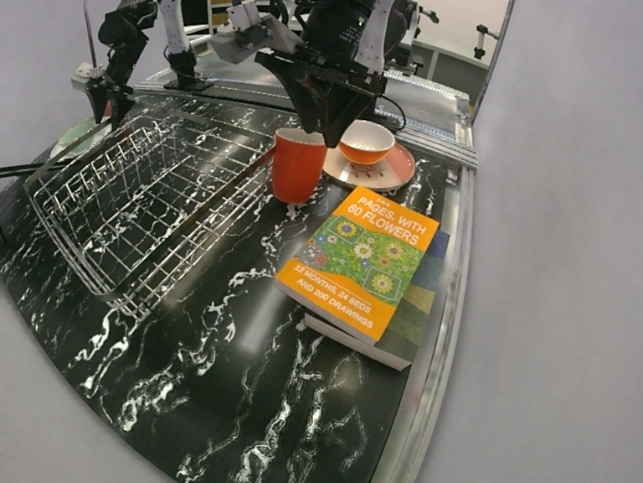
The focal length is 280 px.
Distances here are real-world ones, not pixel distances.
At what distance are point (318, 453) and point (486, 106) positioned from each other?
2.860 ft

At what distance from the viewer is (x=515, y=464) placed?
0.417ft

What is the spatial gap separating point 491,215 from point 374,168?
0.776 ft

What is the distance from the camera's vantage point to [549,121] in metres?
0.259

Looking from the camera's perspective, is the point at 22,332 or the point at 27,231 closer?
the point at 22,332

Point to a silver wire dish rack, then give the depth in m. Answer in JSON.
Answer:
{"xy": [249, 168], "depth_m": 0.337}

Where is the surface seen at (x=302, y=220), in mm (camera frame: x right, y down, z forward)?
(-29, -33, 438)

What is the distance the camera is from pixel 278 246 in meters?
0.402

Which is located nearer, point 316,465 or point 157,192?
point 316,465

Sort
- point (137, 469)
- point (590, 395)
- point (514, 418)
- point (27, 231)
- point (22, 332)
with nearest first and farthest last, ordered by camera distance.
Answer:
1. point (590, 395)
2. point (514, 418)
3. point (137, 469)
4. point (22, 332)
5. point (27, 231)

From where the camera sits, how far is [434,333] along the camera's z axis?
36.4 centimetres

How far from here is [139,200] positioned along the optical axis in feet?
1.452

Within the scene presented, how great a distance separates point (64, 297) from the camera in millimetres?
306

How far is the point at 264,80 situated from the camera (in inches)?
32.33

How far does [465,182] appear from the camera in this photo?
563mm

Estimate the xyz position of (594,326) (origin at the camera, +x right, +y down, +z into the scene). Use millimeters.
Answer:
(183, 57, 120)

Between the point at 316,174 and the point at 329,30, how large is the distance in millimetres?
225

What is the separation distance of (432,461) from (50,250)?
2.262 ft
